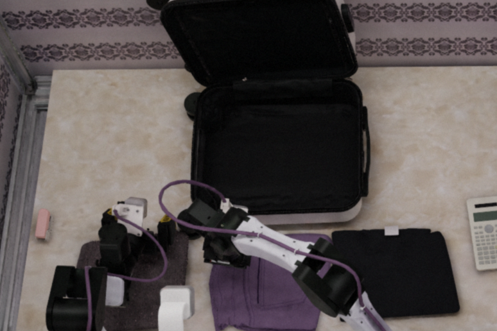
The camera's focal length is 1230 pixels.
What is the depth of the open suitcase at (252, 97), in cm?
282.7
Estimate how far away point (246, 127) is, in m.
2.807
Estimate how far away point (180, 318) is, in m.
1.580
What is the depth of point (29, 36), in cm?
278.1
